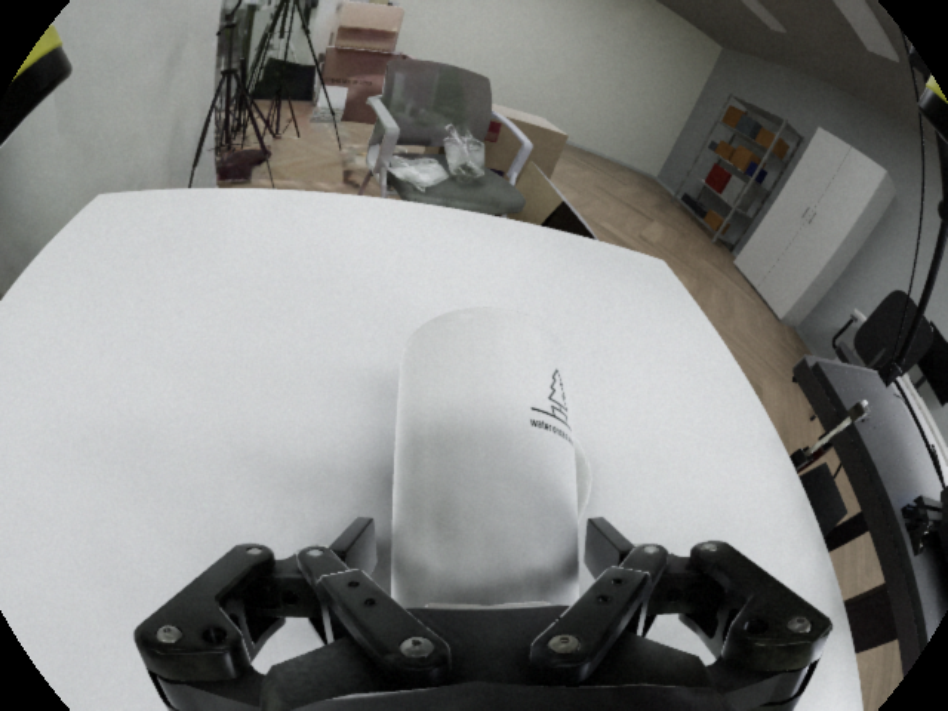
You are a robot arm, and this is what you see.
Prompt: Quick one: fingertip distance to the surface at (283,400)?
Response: The gap is 129mm.

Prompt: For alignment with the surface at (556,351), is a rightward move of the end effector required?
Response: Yes.

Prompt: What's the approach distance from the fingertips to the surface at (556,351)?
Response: 6mm or so.

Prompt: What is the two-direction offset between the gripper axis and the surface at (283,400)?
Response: Go 111mm to the left and 55mm up.

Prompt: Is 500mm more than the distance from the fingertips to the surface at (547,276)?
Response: Yes.

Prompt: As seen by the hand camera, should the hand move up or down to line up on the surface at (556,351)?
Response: Move up in the image.

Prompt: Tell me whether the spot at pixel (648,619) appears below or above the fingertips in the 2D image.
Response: In the 2D image, the spot at pixel (648,619) is below the fingertips.

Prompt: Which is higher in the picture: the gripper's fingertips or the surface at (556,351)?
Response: In the picture, the surface at (556,351) appears higher than the gripper's fingertips.

